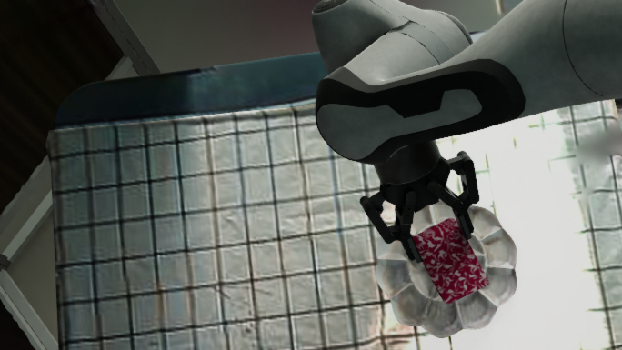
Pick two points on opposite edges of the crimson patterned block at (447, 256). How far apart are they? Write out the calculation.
True span ≈ 9.2 cm
Opposite edges: (432, 226), (467, 294)
Apparent span = √((467 − 432)² + (294 − 226)²) = 76 px
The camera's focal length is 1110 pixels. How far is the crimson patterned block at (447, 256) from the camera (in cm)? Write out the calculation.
Depth = focal length × true span / apparent span = 1110 × 9.2 / 76 = 134.4 cm
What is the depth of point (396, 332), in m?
1.355
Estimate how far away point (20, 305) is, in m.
2.137
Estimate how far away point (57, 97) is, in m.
1.983
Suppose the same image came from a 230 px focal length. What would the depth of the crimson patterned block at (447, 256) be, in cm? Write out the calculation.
Depth = focal length × true span / apparent span = 230 × 9.2 / 76 = 27.8 cm
